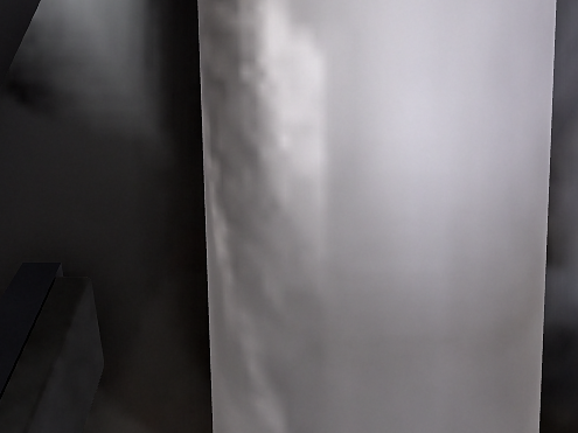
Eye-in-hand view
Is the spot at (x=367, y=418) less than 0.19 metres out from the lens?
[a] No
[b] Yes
b
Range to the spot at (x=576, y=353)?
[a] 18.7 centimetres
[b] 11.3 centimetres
b
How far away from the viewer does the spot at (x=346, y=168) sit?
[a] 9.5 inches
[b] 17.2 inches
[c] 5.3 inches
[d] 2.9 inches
d
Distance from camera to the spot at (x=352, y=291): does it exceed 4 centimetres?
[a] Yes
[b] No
a
